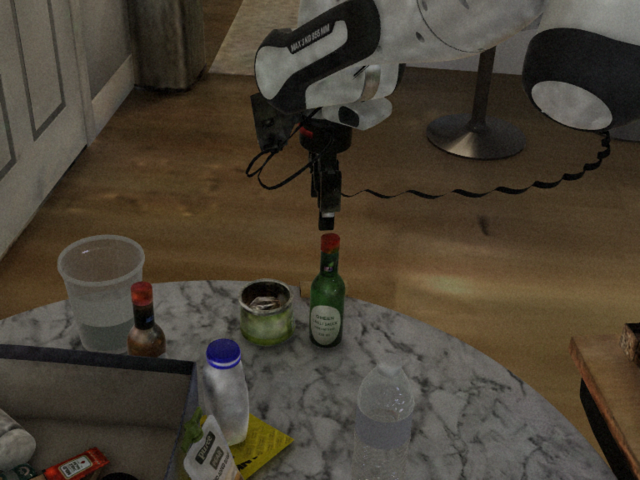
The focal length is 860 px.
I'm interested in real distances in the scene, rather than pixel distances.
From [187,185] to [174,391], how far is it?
6.877 ft

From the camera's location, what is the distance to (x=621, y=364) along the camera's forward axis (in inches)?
45.36

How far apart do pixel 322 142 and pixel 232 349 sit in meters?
0.32

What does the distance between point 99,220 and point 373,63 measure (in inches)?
84.85

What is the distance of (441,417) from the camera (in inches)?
44.48

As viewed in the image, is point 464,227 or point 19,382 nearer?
point 19,382

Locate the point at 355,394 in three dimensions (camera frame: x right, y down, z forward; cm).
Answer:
(4.8, 20.8, 116.1)

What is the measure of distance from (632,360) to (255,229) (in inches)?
72.18

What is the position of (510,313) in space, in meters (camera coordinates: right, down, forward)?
(0.557, 0.216, 2.530)

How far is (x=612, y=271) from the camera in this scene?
2727 mm

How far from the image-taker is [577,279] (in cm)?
268.4

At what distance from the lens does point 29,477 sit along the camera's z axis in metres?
1.01

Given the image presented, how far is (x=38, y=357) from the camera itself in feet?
3.43

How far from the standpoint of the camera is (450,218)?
9.712ft

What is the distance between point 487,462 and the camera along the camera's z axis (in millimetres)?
1069

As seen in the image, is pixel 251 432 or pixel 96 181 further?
pixel 96 181

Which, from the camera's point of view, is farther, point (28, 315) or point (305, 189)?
point (305, 189)

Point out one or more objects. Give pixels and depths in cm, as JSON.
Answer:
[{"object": "white bottle", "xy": [234, 397], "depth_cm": 102.2}, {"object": "green bottle", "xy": [319, 319], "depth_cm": 120.8}, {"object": "yellow packet", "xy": [242, 456], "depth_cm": 105.7}, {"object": "open round can", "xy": [261, 301], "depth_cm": 124.3}, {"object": "clear plastic water bottle", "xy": [382, 447], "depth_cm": 95.3}]
